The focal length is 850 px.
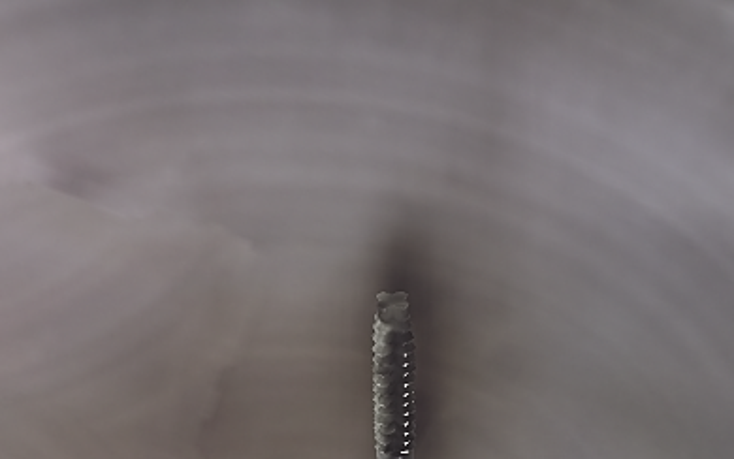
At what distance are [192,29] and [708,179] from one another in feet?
0.219

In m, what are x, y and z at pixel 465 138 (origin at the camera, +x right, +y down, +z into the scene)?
(0.012, -0.011, 0.105)

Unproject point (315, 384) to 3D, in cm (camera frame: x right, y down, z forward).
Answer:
(-0.7, 2.2, 11.9)

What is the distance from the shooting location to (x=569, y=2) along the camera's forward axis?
9.8 cm

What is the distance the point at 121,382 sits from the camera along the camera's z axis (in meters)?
0.119

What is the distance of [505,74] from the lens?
0.102m

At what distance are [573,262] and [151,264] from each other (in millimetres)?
56

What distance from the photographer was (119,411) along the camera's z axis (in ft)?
0.397

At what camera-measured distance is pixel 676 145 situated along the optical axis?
10.5cm

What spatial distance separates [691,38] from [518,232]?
0.032 metres

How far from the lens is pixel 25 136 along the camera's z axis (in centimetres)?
10.4

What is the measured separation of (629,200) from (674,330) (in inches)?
0.84

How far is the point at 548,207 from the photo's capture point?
0.357 feet

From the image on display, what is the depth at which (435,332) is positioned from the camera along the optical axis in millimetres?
116

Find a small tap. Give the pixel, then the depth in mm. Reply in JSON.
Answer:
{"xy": [388, 394], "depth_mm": 112}
